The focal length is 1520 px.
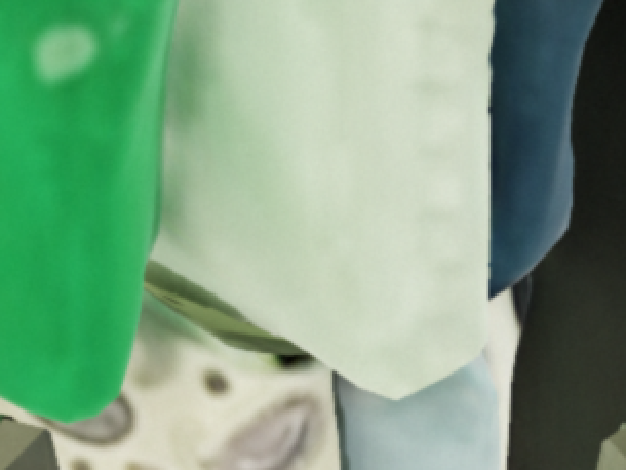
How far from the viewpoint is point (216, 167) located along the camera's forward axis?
0.854ft

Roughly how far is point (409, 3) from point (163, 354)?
81mm

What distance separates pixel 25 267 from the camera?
0.217 m

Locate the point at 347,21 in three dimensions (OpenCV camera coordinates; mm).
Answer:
(6, -34, 240)

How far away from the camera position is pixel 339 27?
0.241 metres

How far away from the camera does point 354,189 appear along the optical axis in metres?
0.243

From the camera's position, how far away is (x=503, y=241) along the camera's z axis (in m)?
0.277

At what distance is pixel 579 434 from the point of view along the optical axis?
0.350 metres

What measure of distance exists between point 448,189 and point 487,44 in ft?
0.083

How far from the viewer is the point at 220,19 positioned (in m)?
0.254

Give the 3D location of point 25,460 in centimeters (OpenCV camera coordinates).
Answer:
(-2.5, 2.0, 13.4)

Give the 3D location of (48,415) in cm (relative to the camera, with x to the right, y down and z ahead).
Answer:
(-3.9, 2.7, 22.4)

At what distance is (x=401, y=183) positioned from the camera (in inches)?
9.48

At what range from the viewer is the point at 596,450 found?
34.9 centimetres
